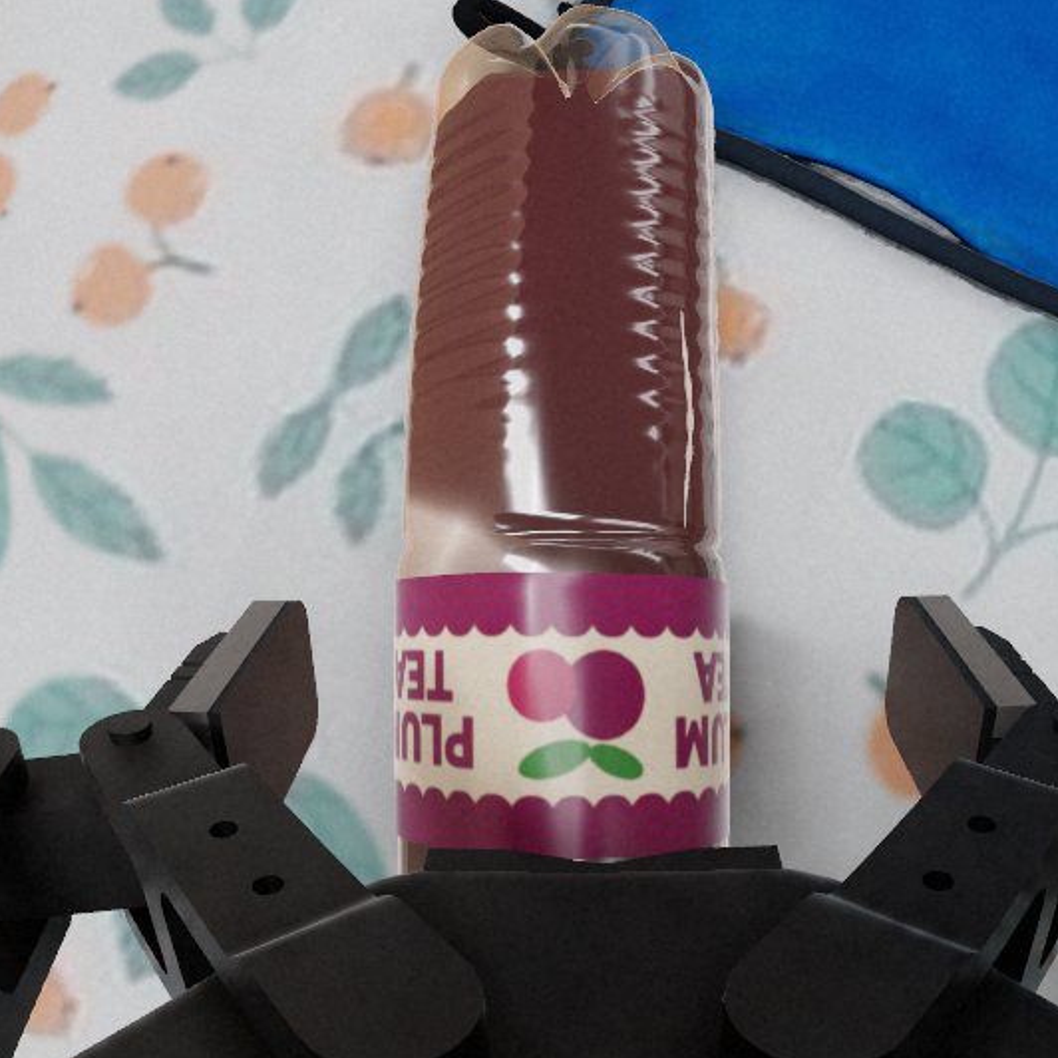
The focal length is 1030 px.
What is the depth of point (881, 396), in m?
0.23
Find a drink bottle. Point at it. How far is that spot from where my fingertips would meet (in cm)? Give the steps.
Where the fingertips would meet: pixel (600, 644), depth ≈ 15.2 cm
Drink bottle: pixel (577, 351), depth ≈ 17.1 cm
Ahead = object depth - fingertip depth = 17.1 - 15.2 = 1.9 cm
Right of the fingertips ≈ -0.4 cm
Down from the fingertips ≈ -4.7 cm
Total distance = √(ahead² + right² + down²) = √(1.9² + (-0.4)² + (-4.7)²) = 5.1 cm
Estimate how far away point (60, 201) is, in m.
0.24
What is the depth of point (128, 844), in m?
0.09
